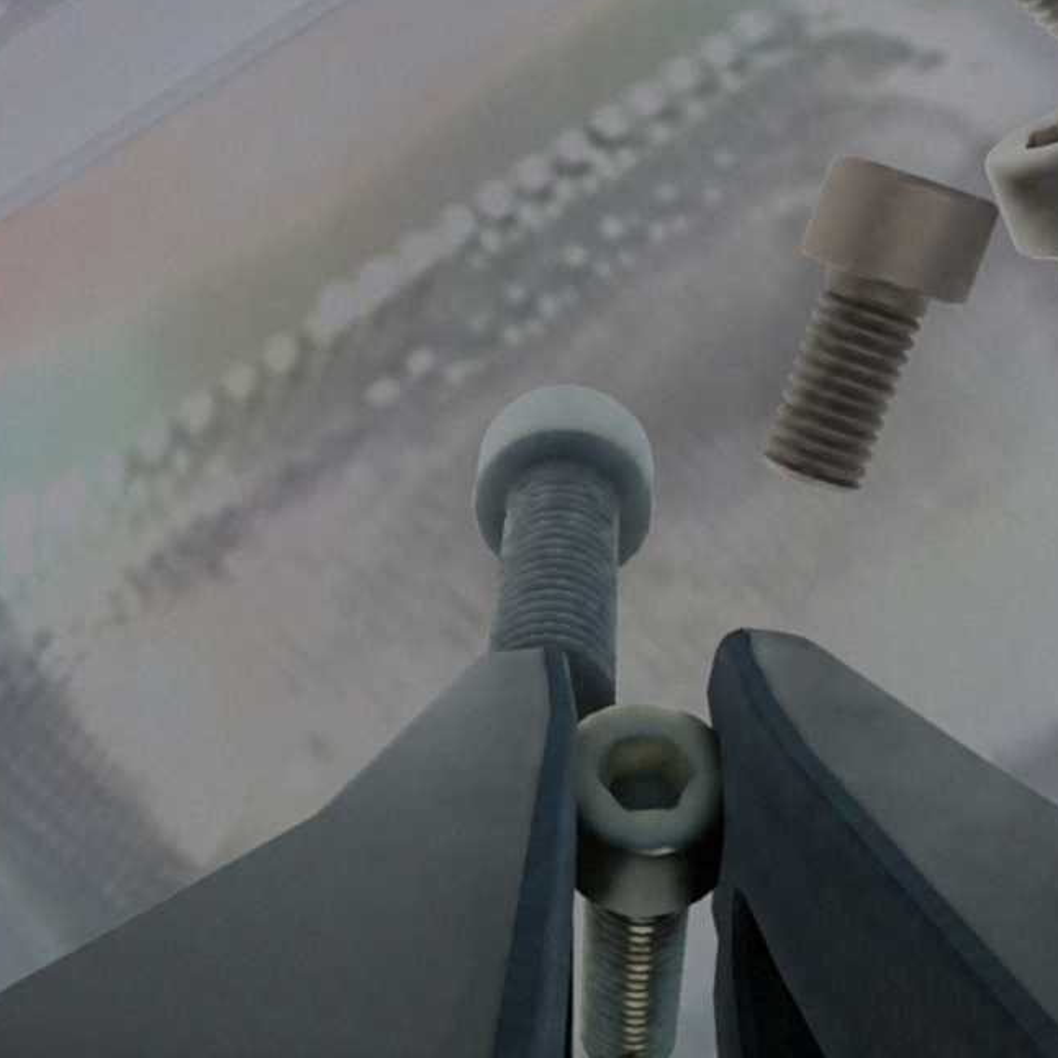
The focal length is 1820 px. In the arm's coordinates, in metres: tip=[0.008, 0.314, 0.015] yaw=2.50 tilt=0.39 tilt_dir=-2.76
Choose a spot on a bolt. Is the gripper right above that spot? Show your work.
Bolt: pixel (914, 253)
Spot straight below the gripper: (612, 706)
Gap right in the image ≈ 0.028 m
Gap up in the image ≈ 0.026 m
Image right, in the arm's axes = (cos(yaw), sin(yaw)) = (cos(2.50), sin(2.50)) = (-0.801, 0.598)
Image up, in the arm's axes = (-sin(yaw), cos(yaw)) = (-0.598, -0.801)
Move = gap right × image right + gap up × image up = 0.028 × (-0.801, 0.598) + 0.026 × (-0.598, -0.801) = (-0.038, -0.004) m
Goal = tip + move = (0.008, 0.314) + (-0.038, -0.004) = (-0.030, 0.310) m
Distance to move = √((-0.038)² + (-0.004)²) = 0.038 m
Lined up (within 0.02 m)? 0.038 ≥ 0.02, so no
